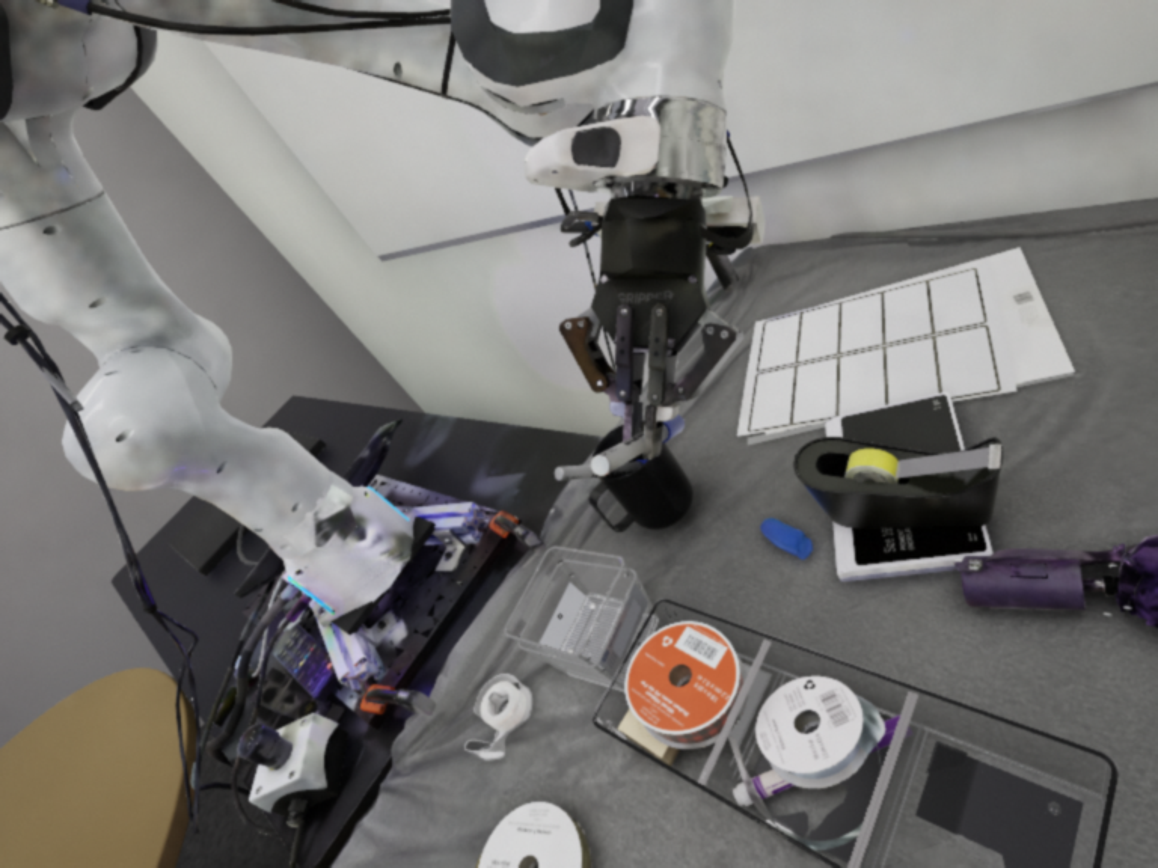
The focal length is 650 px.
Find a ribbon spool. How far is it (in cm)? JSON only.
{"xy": [836, 719], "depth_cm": 47.0}
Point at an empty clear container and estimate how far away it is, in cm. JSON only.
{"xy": [569, 611], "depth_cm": 66.5}
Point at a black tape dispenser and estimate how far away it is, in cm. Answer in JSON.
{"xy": [961, 482], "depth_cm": 51.3}
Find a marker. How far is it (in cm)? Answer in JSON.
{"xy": [603, 463], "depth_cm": 40.2}
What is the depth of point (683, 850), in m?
0.493
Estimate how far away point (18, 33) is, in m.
0.431
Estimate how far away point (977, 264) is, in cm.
76.0
